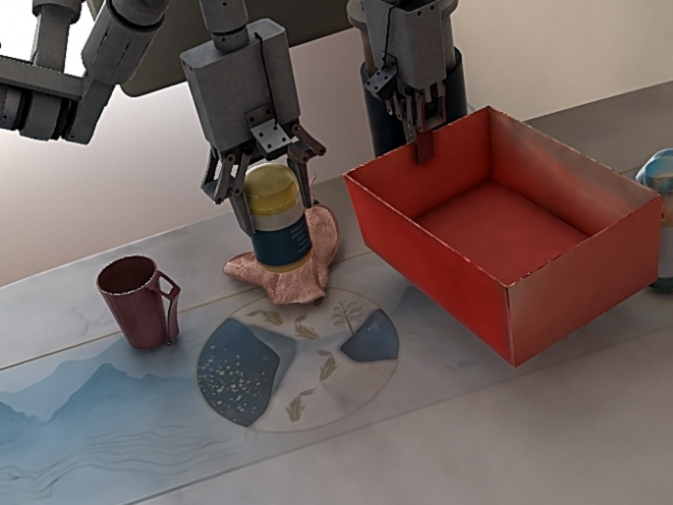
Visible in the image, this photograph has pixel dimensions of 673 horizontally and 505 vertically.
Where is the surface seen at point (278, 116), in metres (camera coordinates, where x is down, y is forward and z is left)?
(-0.133, 0.997, 0.057)

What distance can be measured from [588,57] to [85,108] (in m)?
1.363

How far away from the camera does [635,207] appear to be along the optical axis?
3.648 feet

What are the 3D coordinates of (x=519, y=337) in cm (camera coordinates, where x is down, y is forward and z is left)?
(8.4, 104.5, -18.0)

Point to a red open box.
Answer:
(564, 232)

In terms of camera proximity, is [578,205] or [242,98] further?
[578,205]

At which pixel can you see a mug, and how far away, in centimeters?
[127,286], 127.7 centimeters

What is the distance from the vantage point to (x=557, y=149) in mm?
1182

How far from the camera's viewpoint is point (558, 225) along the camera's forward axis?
123.1cm

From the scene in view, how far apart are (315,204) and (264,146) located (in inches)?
16.33

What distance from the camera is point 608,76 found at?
2.075 m

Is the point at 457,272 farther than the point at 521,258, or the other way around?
the point at 521,258

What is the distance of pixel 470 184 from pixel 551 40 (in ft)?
3.477

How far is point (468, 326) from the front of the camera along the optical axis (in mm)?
1117

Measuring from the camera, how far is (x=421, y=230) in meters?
1.092

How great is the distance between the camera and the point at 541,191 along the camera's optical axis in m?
1.245

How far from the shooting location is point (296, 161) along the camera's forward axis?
1.049 m

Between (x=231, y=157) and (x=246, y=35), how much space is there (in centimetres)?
12.2
